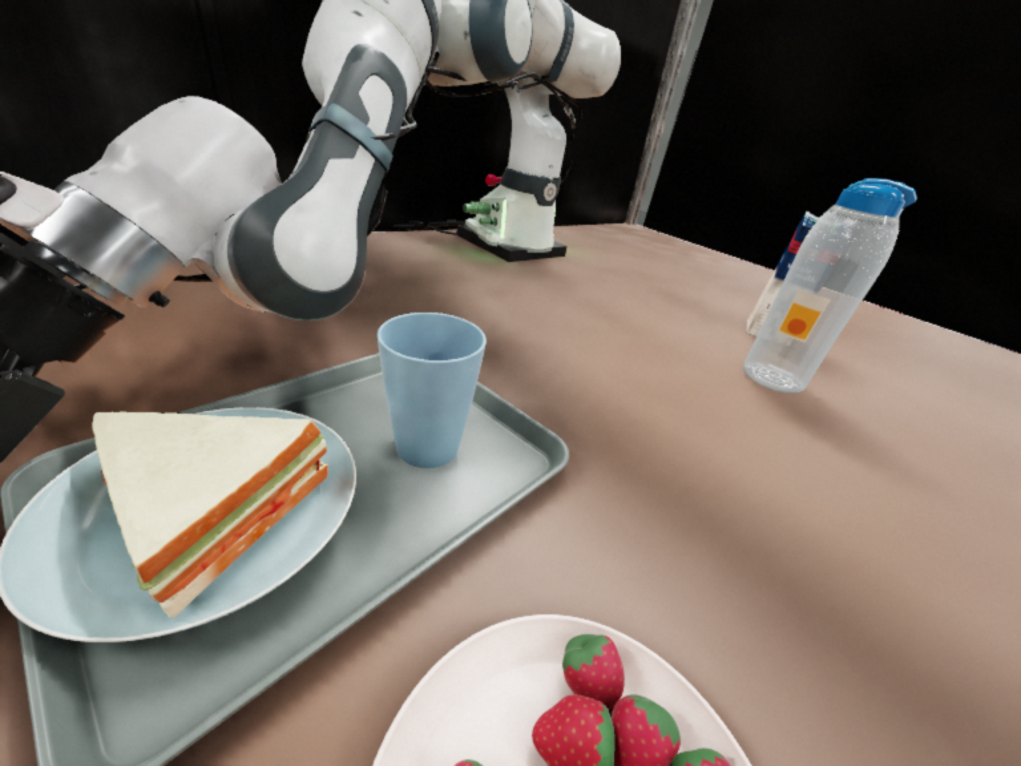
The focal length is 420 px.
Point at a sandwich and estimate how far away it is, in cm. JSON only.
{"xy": [201, 488], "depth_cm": 23.3}
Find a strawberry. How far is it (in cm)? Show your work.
Position in the image: (574, 725)
Edge pixels: (533, 730), (613, 730)
Size in pixels = 613 − 533 = 80 px
Physical size ≈ 3.9 cm
Depth = focal length × physical size ÷ size in pixels = 420 × 3.9 ÷ 80 = 20.5 cm
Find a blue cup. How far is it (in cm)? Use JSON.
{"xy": [440, 375], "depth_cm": 29.7}
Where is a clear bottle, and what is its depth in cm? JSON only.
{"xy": [848, 274], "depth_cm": 47.8}
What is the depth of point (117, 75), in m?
0.60
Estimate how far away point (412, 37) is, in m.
0.43
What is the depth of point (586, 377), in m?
0.54
